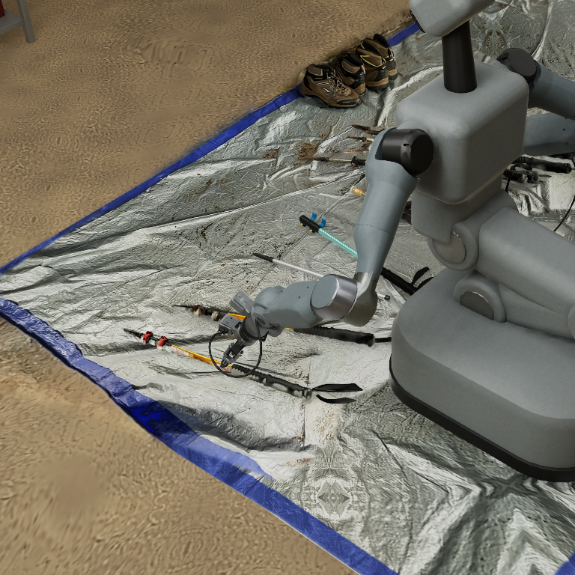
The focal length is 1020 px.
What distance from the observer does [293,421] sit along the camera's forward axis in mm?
2612

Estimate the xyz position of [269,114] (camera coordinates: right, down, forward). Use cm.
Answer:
(-6.6, -64.7, 381.2)

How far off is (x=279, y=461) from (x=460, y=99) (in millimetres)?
969

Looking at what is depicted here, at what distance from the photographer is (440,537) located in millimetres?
2309

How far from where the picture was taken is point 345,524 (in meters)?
2.354

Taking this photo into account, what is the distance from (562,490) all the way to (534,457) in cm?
13.0

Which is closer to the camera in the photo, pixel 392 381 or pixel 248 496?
pixel 248 496

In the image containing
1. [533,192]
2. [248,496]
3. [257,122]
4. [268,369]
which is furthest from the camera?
[257,122]

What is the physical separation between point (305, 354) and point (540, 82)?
37.14 inches

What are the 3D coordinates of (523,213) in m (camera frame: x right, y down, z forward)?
(0.748, -0.236, 3.238)

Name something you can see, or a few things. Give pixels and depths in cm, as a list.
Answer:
- teal pole [308,222]: 322.0 cm
- orange hiking pole [296,389]: 265.8 cm
- brown laced boot [308,87]: 379.7 cm

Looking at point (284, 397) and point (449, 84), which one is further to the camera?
point (284, 397)

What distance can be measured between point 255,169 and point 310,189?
231 mm

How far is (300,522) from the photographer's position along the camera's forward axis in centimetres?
236.6

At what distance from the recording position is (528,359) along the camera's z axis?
236.3cm

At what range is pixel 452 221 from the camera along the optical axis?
2397 mm

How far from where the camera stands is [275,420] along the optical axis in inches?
103.04

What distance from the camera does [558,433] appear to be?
2.262m
